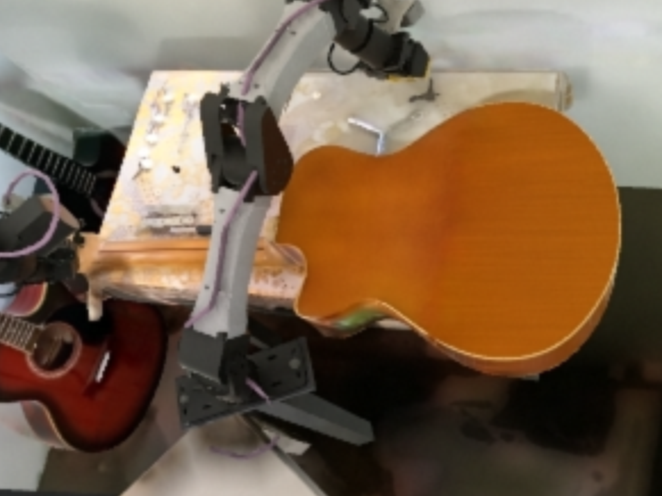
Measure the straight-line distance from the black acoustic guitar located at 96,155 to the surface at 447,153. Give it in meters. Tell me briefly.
Roughly 1.026 m.
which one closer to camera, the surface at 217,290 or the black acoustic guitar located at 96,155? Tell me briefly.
The surface at 217,290 is in front.
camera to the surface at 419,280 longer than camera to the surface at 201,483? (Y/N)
N
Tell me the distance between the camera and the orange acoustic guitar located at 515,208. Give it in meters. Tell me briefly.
About 0.889 m from the camera.
